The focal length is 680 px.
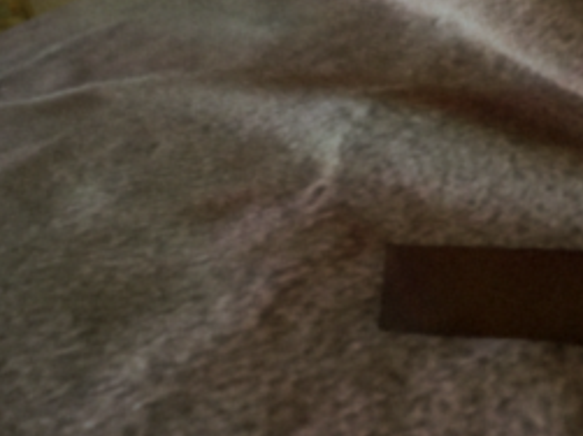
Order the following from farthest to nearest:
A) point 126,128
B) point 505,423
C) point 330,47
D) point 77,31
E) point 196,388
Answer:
point 77,31 → point 330,47 → point 126,128 → point 196,388 → point 505,423

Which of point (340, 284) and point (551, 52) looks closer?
point (340, 284)

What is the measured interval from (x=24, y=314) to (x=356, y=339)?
0.11m

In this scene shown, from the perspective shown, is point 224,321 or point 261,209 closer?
point 224,321

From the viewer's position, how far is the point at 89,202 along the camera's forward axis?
0.909ft

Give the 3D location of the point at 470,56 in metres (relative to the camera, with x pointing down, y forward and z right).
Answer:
(-0.081, 0.335, 0.089)

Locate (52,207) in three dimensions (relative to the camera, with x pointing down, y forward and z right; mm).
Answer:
(-4, 281, -94)

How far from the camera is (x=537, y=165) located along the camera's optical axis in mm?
216

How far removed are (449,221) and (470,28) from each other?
180 millimetres

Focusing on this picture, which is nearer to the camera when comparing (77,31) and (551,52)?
(551,52)

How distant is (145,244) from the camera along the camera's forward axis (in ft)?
0.78

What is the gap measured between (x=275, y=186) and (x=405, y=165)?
0.05 m

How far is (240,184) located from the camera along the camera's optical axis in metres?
0.27

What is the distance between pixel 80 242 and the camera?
0.25 m

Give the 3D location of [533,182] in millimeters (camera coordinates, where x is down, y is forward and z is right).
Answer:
(-11, 213, 77)

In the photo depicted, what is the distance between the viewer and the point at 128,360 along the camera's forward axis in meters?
0.19

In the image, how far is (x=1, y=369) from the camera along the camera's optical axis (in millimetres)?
196

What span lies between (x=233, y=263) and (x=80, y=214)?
8.5 cm

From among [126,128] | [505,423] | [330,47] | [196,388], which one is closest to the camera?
[505,423]

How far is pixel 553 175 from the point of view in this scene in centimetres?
21.1

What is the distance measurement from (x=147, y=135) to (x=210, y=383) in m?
0.18

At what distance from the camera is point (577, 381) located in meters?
0.15

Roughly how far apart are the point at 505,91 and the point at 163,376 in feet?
0.63
